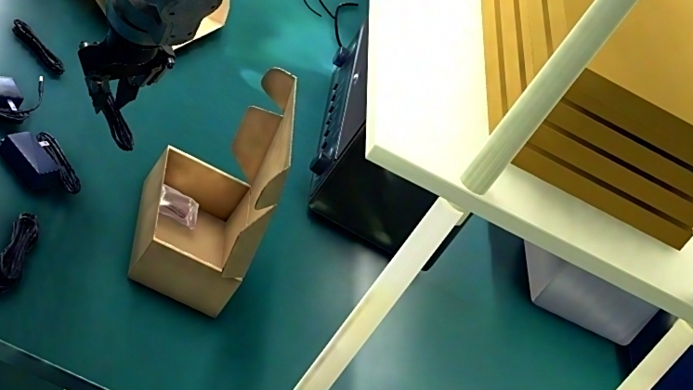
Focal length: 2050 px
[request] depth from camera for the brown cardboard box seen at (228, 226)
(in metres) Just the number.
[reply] 2.17
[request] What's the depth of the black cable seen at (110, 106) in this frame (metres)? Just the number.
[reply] 2.06
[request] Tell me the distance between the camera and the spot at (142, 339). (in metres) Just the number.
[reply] 1.97
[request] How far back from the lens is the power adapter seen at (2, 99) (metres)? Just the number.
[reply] 2.10
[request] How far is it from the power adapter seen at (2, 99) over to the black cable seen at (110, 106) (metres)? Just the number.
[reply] 0.12
